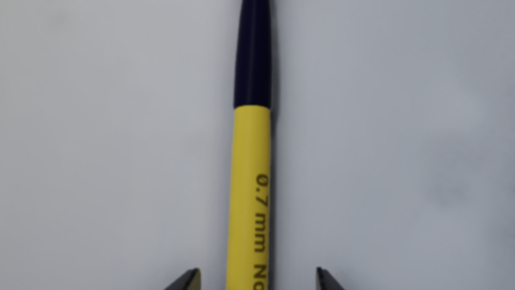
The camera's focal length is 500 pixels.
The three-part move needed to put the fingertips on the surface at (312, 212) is 1.4cm right, 0.8cm up and 2.0cm forward.
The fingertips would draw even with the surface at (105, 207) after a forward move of 2.1cm.
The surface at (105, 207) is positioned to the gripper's left.
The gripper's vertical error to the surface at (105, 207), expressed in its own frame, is 0.9cm up.
